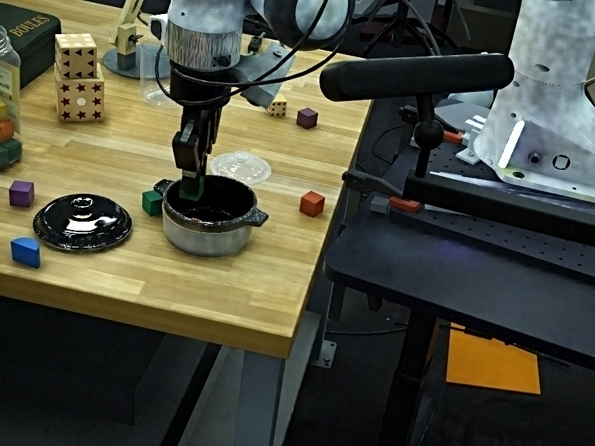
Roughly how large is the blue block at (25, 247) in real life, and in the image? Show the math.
True span ≈ 3.3 cm
Endpoints: (25, 237), (25, 264)
Apparent span = 264 - 237 = 27 px
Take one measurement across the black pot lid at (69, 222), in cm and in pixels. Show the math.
True span ≈ 12.4 cm
Endpoints: (32, 222), (131, 222)
Apparent span = 131 - 32 = 99 px
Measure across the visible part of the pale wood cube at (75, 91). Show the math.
True span ≈ 7.5 cm
Endpoints: (55, 91), (103, 91)
Apparent span = 103 - 55 = 48 px
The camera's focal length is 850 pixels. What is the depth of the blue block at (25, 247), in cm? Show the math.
Distance = focal length × true span / apparent span = 850 × 3.3 / 27 = 103.9 cm
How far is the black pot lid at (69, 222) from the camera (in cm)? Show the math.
Distance = focal length × true span / apparent span = 850 × 12.4 / 99 = 106.5 cm
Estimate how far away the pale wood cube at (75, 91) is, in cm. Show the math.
Distance = focal length × true span / apparent span = 850 × 7.5 / 48 = 132.8 cm
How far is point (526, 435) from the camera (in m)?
1.98
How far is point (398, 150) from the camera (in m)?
1.43
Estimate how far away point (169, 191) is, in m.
1.14
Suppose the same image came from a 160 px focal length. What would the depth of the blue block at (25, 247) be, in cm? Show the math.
Distance = focal length × true span / apparent span = 160 × 3.3 / 27 = 19.6 cm
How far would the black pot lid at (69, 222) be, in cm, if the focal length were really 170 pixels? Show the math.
Distance = focal length × true span / apparent span = 170 × 12.4 / 99 = 21.3 cm
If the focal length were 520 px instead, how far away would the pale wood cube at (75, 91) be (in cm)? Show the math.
Distance = focal length × true span / apparent span = 520 × 7.5 / 48 = 81.2 cm
